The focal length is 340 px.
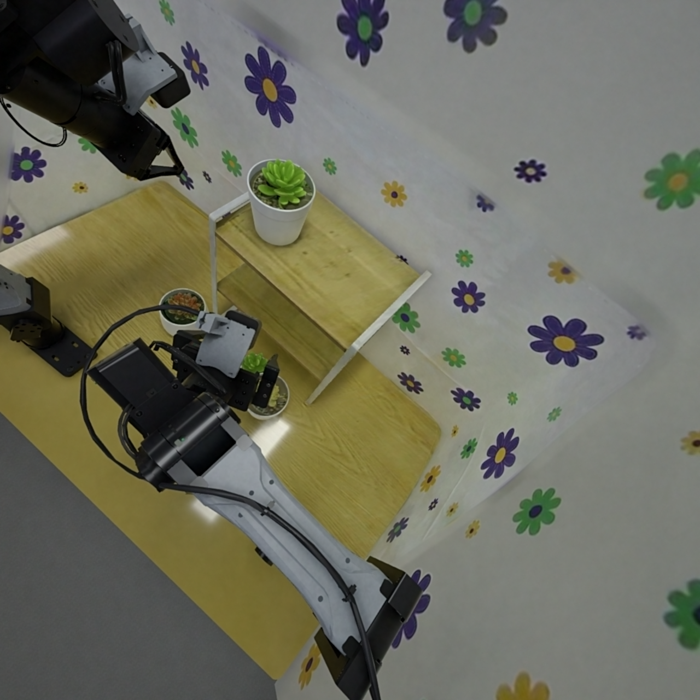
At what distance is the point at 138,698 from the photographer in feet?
3.414

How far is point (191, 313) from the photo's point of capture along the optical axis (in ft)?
1.353

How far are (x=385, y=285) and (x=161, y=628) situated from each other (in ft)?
4.448

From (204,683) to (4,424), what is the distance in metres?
1.119

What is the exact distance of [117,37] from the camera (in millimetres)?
281

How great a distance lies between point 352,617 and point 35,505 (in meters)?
1.413

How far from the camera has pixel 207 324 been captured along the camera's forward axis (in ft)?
1.237

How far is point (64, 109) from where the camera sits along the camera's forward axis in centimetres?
32.0

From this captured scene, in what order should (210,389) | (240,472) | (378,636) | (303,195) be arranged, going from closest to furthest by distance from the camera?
(240,472)
(378,636)
(210,389)
(303,195)

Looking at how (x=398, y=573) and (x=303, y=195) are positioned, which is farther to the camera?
(x=303, y=195)

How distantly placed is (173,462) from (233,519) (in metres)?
0.068

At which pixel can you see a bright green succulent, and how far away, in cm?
(280, 215), 45.2 cm

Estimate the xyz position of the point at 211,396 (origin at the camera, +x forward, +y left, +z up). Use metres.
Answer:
(0.335, 0.137, -0.046)

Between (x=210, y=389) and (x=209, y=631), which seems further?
(x=209, y=631)

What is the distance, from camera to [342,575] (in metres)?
0.276

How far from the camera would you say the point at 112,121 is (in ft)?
1.186

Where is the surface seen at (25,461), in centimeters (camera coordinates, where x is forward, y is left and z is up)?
(117.4, 113.3, -39.0)

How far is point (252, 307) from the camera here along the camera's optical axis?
66.3 cm
